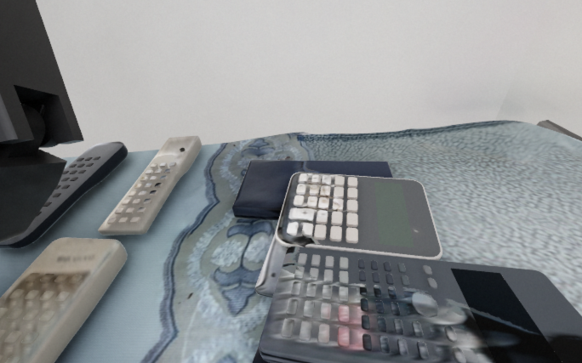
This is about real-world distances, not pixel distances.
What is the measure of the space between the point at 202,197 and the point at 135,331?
13.1cm

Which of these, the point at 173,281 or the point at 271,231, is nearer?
the point at 173,281

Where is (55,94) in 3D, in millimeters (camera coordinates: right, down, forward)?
(-114, -42, 128)

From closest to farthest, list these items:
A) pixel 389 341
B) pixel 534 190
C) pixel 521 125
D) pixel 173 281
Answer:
pixel 389 341
pixel 173 281
pixel 534 190
pixel 521 125

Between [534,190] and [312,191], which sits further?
[534,190]

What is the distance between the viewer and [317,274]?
0.530 feet

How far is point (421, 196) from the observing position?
0.711 feet

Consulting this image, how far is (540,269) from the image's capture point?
182 mm

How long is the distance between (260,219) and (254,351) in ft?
0.357

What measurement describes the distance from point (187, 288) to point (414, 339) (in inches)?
5.84

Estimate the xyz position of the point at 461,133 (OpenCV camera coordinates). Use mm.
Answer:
(221, -62, 341)

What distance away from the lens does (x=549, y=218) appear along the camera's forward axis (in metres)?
0.218

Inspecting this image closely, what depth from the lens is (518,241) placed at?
0.202 metres

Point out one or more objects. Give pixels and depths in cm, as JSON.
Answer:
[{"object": "dark grey scientific calculator", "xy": [360, 297], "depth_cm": 14.6}, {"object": "beige remote", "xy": [48, 314], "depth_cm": 15.4}]

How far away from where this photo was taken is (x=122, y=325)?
0.169 metres

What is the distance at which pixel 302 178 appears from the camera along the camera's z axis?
0.784ft

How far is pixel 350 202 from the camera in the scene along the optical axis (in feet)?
0.697

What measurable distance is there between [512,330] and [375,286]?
0.065 meters
